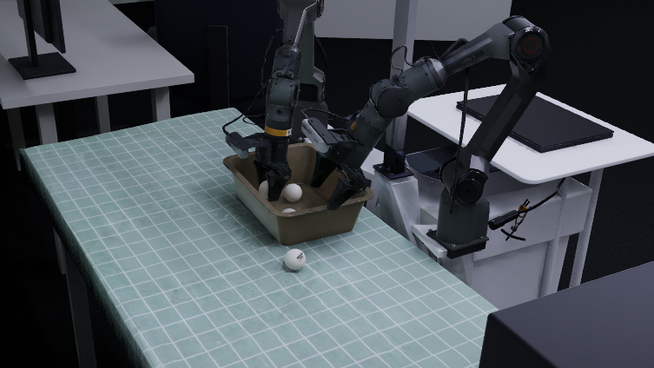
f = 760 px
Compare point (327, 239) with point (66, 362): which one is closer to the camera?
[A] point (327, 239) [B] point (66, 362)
[A] point (327, 239)

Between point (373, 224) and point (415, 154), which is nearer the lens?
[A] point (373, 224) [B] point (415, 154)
[A] point (373, 224)

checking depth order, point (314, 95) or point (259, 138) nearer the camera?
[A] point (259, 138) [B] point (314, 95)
[A] point (259, 138)

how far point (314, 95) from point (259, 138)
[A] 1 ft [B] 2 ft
[A] 1 ft

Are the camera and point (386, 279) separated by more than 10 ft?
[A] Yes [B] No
[B] No

